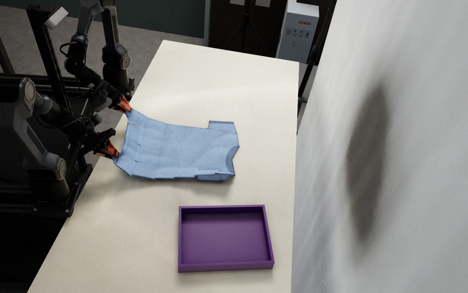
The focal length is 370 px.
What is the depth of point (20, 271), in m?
1.545
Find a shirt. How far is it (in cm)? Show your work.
Location: (170, 150)
Edge pixels: (124, 140), (233, 156)
Span in pixels = √((233 - 124)² + (156 - 140)²) = 110 px
Real span ≈ 40.2 cm
Depth = focal length · real span / span in pixels = 370 · 40.2 / 110 = 135.2 cm
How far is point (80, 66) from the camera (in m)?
1.234
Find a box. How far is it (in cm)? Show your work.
Location: (239, 244)
Edge pixels: (178, 239), (270, 236)
Span in pixels = √((270 - 178)² + (239 - 236)²) = 92 px
Real span ≈ 27.9 cm
Depth = focal length · real span / span in pixels = 370 · 27.9 / 92 = 112.2 cm
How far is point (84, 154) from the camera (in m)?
1.220
